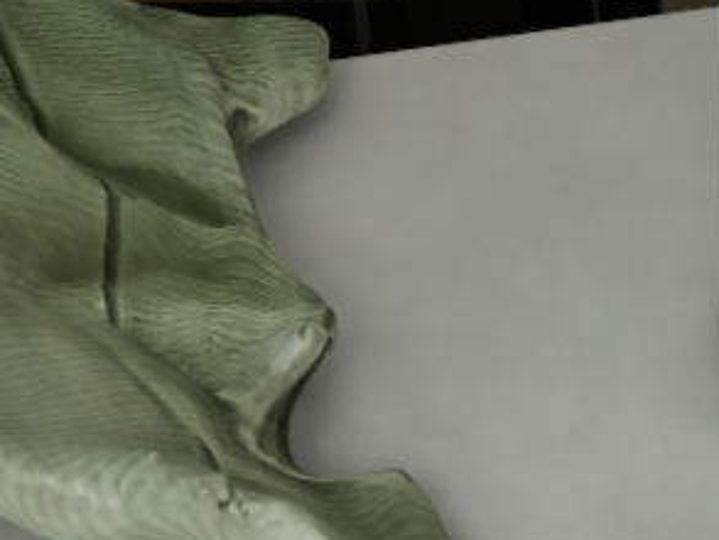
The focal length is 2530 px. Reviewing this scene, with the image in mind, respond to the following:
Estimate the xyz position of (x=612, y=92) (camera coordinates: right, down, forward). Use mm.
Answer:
(88, -62, 887)

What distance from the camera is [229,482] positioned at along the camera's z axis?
681 millimetres

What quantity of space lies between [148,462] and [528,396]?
139 mm

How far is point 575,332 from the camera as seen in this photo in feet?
2.571

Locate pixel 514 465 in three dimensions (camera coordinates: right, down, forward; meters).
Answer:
(0.045, 0.057, 0.738)

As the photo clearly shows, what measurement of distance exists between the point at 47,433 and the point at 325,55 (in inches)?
10.35

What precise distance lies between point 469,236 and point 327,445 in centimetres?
10.8

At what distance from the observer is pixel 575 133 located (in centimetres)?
86.9

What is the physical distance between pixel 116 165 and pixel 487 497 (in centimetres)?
16.8

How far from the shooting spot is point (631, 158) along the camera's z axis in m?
0.854

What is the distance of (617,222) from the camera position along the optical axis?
82.6 cm

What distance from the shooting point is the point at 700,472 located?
0.727 m

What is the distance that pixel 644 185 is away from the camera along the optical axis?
841 millimetres

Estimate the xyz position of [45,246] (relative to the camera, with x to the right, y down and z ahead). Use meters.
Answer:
(-0.093, -0.007, 0.749)

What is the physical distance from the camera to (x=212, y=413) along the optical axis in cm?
71.9

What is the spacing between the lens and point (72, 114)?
31.91 inches
